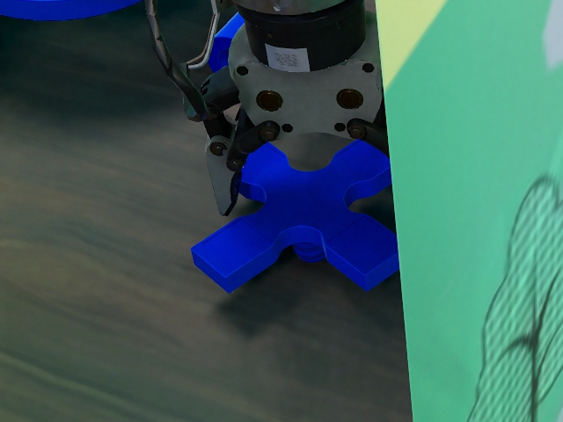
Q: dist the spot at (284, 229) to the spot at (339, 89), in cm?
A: In the real scene, the spot at (284, 229) and the spot at (339, 89) are separated by 10 centimetres, point to point.
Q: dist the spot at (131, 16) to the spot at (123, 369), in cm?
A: In the real scene, the spot at (131, 16) and the spot at (123, 369) are separated by 30 centimetres, point to point.
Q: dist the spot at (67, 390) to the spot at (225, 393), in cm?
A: In the real scene, the spot at (67, 390) and the spot at (225, 393) are separated by 8 centimetres, point to point.
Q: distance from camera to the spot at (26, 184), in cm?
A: The photo places the spot at (26, 184) at a depth of 93 centimetres.
